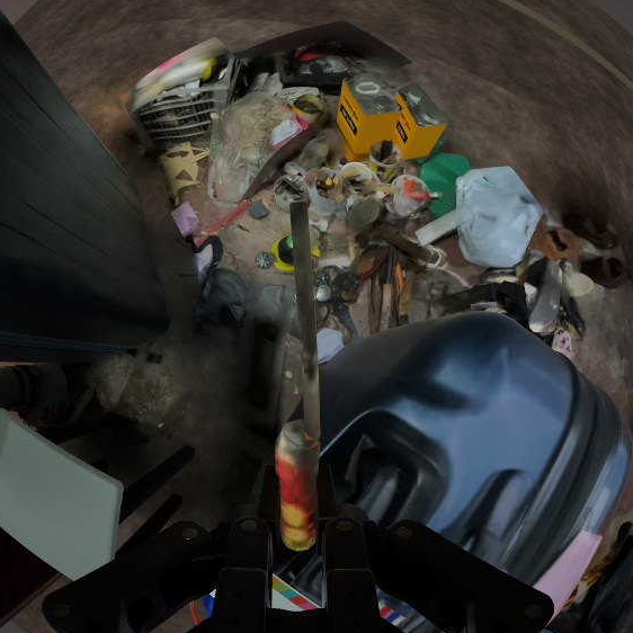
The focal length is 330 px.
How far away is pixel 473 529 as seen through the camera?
0.495 feet

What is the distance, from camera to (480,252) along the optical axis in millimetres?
790

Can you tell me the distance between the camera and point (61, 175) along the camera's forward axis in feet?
1.17

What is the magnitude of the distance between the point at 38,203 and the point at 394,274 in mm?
766

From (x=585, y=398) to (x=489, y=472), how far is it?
101 mm

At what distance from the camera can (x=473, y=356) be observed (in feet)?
0.60

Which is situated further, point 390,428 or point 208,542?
point 390,428

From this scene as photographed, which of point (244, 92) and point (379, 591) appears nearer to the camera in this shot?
point (379, 591)

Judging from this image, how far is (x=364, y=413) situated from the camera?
0.664ft

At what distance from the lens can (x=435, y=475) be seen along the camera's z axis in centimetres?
15.8

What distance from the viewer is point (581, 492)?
0.16 meters

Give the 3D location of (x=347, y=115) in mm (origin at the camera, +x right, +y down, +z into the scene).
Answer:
(93, -561, 793)

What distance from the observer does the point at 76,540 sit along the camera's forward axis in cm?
31.5

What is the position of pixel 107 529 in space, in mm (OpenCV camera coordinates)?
(-290, 302, 323)

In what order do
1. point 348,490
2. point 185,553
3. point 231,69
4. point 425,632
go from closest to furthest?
point 185,553 < point 425,632 < point 348,490 < point 231,69

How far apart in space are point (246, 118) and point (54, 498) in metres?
0.87

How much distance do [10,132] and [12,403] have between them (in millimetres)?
602
